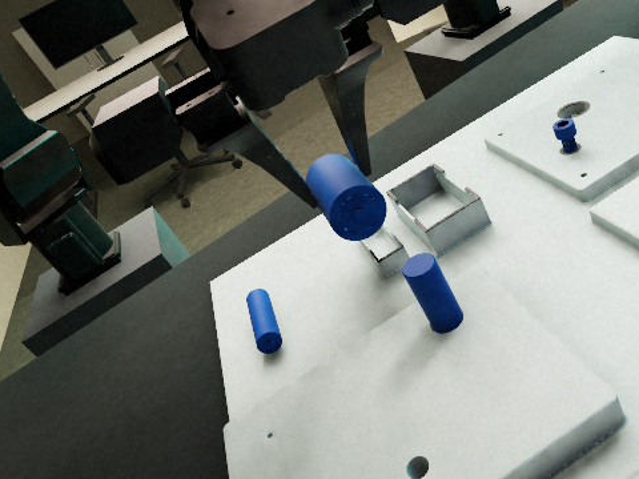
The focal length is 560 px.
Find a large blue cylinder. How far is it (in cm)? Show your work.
Position in the image: (341, 184)
Opposite edges: (322, 212), (369, 181)
Size in the image = sqrt((369 - 322)^2 + (212 - 181)^2) = 56 px
Real size ≈ 3.1 cm
Depth = focal length * real size / size in the image = 560 * 3.1 / 56 = 31.0 cm
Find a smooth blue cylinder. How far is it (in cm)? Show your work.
Position in the image: (433, 297)
Opposite edges: (413, 255), (451, 331)
Size in the image = sqrt((451 - 413)^2 + (331 - 255)^2) = 85 px
Real size ≈ 4.0 cm
Depth = focal length * real size / size in the image = 560 * 4.0 / 85 = 26.4 cm
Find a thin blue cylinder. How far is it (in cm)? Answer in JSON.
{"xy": [266, 331], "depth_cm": 32.0}
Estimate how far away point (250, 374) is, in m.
0.319
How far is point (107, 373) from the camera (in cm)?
39.7
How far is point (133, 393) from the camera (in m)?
0.364
